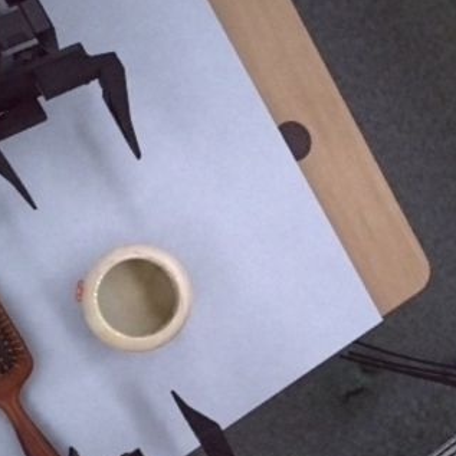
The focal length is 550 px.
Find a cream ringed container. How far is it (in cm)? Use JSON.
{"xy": [138, 302], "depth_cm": 60.2}
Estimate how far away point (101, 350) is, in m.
0.596
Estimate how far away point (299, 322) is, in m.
0.656
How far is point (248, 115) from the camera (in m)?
0.634
